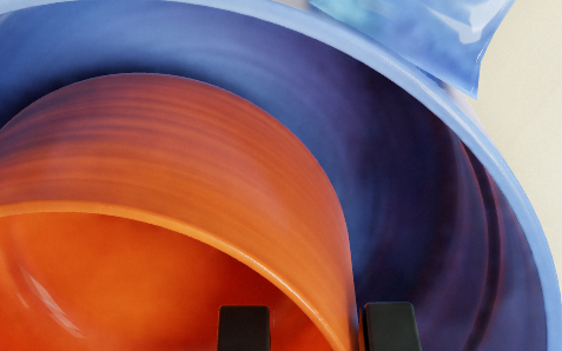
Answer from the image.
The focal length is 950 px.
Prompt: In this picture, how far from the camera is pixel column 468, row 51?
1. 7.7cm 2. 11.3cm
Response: 2.

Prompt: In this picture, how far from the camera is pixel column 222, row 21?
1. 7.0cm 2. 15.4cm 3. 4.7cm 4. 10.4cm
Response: 2.

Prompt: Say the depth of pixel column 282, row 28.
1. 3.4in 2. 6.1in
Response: 2.

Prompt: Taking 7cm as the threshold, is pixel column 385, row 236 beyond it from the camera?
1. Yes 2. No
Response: 1.

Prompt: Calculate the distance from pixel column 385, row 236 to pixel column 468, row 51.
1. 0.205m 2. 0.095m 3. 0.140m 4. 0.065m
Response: 4.

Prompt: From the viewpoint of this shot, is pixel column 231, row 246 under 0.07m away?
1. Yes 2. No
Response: 2.

